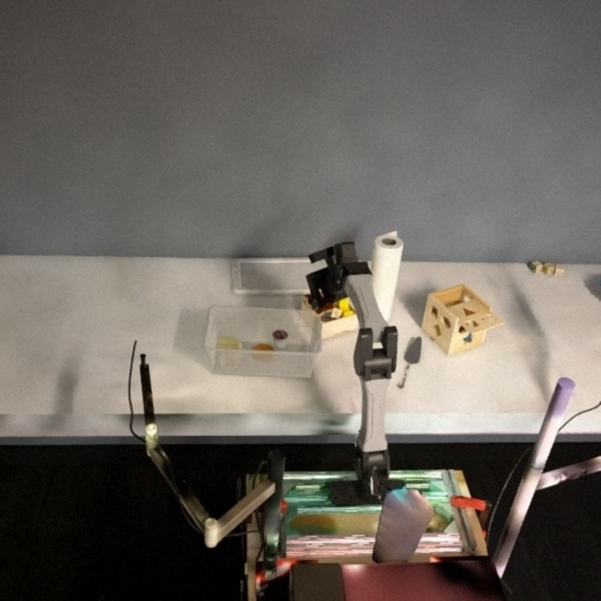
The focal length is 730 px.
<question>Give the depth of the metal cake server at pixel <412, 358> relative to the camera. Roughly is fine.</question>
<answer>The depth of the metal cake server at pixel <412, 358> is 2.2m.</answer>
<question>Give the depth of the point at <585, 214> relative to the camera. Roughly is fine.</question>
<answer>The depth of the point at <585, 214> is 2.6m.</answer>
<question>Give the depth of the wooden shape sorter box at pixel <450, 340> relative to the camera. Roughly is fine.</question>
<answer>The depth of the wooden shape sorter box at pixel <450, 340> is 2.2m.</answer>
<question>Give the depth of the clear plastic bin at pixel <305, 323> relative to the camera. Roughly is fine.</question>
<answer>The depth of the clear plastic bin at pixel <305, 323> is 2.2m.</answer>
<question>Give the depth of the point at <537, 125> relative to the camera. Roughly is fine.</question>
<answer>The depth of the point at <537, 125> is 2.4m.</answer>
